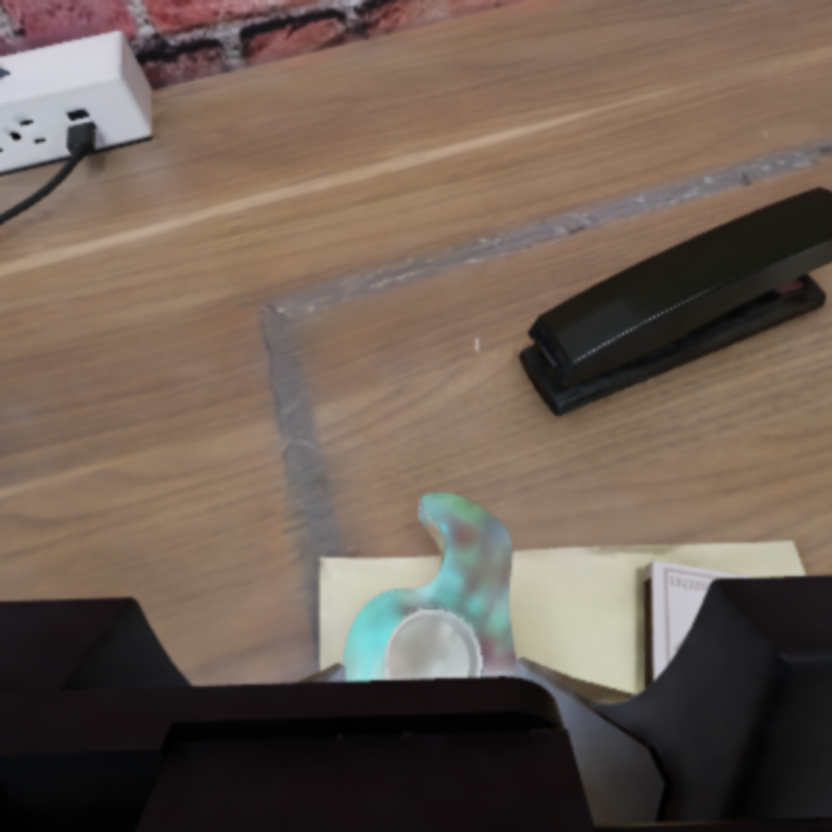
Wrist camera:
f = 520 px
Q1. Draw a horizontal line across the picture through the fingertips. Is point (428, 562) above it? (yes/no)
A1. Yes.

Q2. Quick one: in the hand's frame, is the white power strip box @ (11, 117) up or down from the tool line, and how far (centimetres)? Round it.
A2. It's 17 centimetres up in the gripper's frame.

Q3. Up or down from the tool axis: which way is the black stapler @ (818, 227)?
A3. Move the gripper up.

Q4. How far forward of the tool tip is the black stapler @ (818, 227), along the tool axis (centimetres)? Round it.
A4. About 12 centimetres.

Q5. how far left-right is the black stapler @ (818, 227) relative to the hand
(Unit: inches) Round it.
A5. 7 inches right, roughly.

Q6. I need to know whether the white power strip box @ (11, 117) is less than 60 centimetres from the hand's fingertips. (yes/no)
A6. yes

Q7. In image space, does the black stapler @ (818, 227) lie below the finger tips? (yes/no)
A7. No.

